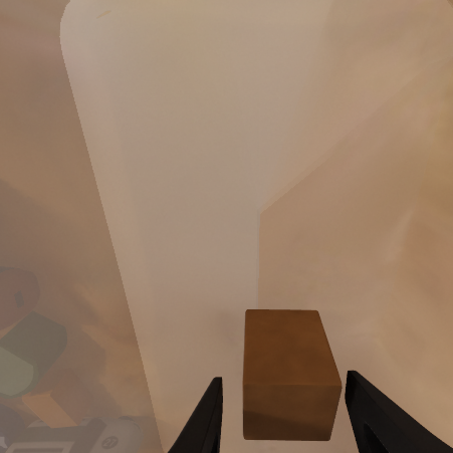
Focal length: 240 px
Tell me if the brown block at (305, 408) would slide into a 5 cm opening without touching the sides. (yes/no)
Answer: Yes
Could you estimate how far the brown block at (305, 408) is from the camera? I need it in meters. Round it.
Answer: 0.07
